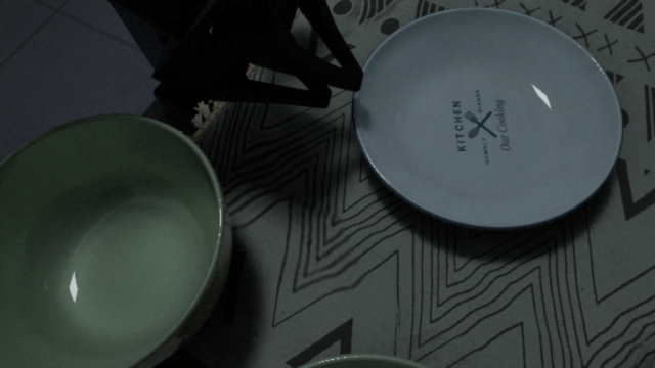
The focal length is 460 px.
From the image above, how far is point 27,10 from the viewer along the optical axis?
1.557 meters

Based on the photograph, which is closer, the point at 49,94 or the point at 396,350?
the point at 396,350

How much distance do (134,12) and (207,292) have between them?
0.465ft

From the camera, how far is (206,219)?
29.3 cm

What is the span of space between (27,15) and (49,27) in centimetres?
11.1

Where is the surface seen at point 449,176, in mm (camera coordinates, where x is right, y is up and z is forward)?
(81, 5, 302)

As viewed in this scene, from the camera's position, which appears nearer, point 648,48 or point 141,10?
point 141,10

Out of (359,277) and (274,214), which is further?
(274,214)

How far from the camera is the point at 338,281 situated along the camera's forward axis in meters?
0.283

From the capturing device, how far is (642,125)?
0.313m

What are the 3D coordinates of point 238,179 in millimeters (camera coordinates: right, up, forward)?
(-61, 3, 317)

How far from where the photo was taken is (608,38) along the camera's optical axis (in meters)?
0.344

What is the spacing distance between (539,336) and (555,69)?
180mm

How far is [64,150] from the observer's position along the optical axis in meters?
0.275

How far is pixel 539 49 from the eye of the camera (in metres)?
0.322

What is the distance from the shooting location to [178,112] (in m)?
1.018

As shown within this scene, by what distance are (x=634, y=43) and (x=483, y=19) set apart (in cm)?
11.7
